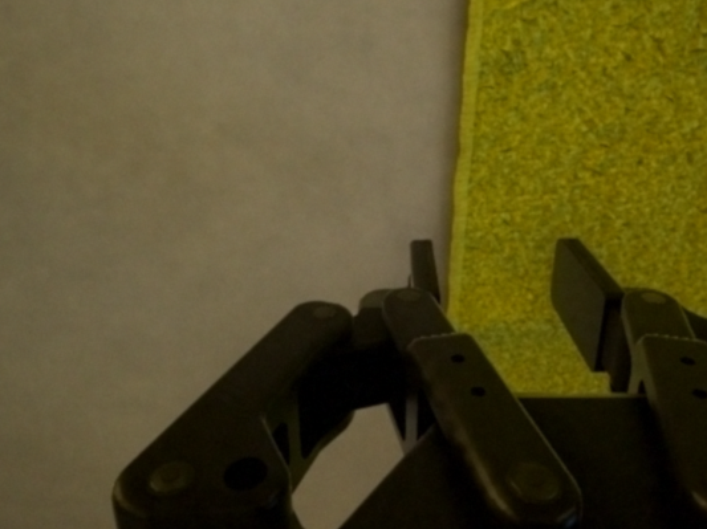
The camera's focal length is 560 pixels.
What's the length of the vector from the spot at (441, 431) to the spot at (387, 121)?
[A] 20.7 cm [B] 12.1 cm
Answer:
[B]
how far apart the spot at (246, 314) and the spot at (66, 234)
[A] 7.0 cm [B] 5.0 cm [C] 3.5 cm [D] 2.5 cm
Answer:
[A]
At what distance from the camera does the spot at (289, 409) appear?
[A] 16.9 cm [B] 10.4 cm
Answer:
[B]
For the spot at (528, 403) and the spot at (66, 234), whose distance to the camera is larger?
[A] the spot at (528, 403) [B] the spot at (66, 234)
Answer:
[B]
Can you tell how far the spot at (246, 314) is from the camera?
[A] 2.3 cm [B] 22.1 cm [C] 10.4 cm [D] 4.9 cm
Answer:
[B]
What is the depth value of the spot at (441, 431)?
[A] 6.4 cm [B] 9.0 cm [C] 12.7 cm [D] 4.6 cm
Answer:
[B]
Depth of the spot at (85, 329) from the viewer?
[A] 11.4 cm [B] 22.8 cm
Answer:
[B]
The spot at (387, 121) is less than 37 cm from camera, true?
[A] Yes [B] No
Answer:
[A]
